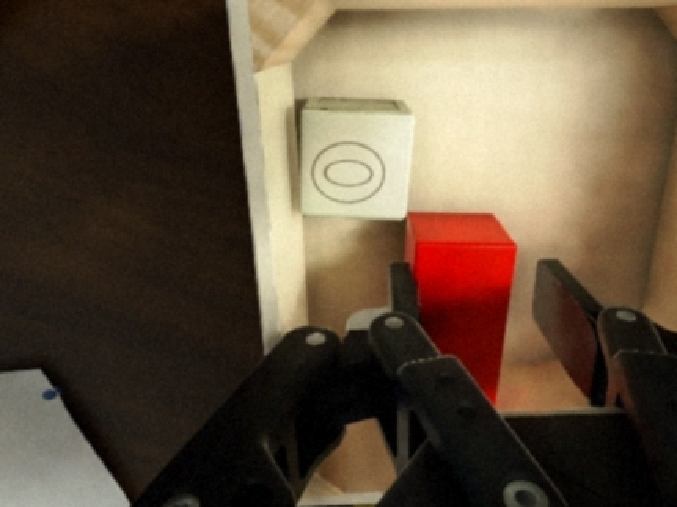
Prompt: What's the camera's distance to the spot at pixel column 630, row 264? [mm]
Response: 177 mm

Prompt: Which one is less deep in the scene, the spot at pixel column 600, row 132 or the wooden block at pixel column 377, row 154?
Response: the wooden block at pixel column 377, row 154

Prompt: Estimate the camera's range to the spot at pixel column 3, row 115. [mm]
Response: 169 mm

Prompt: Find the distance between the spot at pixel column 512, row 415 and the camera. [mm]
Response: 97 mm

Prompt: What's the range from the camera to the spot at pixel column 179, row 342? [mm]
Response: 200 mm

